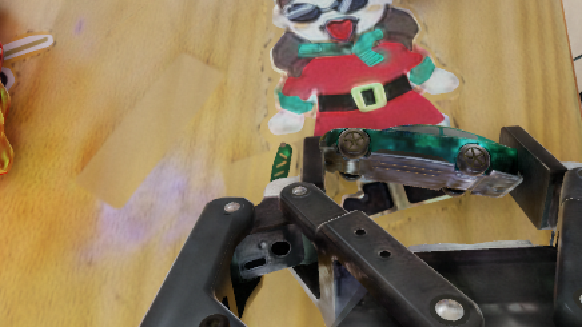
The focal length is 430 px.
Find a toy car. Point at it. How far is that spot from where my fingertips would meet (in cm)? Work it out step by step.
Where the fingertips would meet: at (407, 146), depth ~ 17.3 cm
Toy car: at (398, 159), depth ~ 14.7 cm
Forward = object depth - fingertip depth = 14.7 - 17.3 = -2.6 cm
Right of the fingertips ~ -0.8 cm
Down from the fingertips ~ 0.4 cm
Distance = sqrt(forward**2 + right**2 + down**2) = sqrt((-2.6)**2 + (-0.8)**2 + 0.4**2) = 2.7 cm
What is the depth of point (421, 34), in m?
0.213
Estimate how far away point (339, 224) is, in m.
0.098
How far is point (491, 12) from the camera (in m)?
0.216
